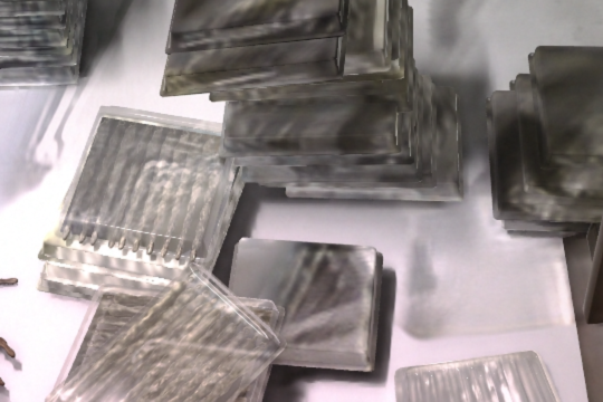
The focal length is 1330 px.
Range to the clear plastic container located at (165, 197), in meters? Close to 1.248m.
Could you tell me the width of the clear plastic container located at (165, 197), in meters? Looks like 0.147m.
What distance is there between the plastic case located at (182, 74) and the clear plastic case located at (343, 334), in meters? Around 0.272m.
please estimate depth for the clear plastic case located at (343, 334)
Give it in meters. Estimated at 1.198m.
Range to the plastic case located at (182, 74), in meters? Approximately 1.166m.
